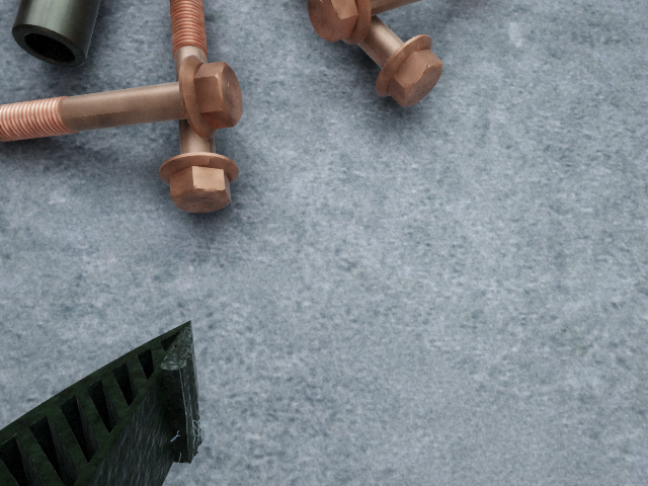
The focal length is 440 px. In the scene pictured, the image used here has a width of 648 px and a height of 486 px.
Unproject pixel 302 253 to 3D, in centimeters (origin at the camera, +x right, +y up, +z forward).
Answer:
(-0.6, -0.3, 12.1)

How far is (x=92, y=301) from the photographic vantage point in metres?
0.117

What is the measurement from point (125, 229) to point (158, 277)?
0.67 inches

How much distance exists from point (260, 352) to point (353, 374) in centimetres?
2.5

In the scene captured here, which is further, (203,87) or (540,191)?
(540,191)

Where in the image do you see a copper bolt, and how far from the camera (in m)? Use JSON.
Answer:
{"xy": [219, 92], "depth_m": 0.102}

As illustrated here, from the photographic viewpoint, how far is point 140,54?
0.440 ft

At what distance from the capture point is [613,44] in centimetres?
13.9

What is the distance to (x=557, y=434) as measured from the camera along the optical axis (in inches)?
4.43

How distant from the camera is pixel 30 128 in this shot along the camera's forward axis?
0.116 m

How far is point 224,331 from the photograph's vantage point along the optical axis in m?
0.116

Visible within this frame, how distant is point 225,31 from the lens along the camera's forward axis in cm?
13.7

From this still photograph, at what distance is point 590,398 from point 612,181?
0.062 metres

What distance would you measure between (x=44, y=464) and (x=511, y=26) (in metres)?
0.159

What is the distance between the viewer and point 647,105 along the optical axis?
134mm

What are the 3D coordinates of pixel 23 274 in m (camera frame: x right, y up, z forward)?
(-0.081, -0.009, 0.118)

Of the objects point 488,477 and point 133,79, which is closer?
point 488,477
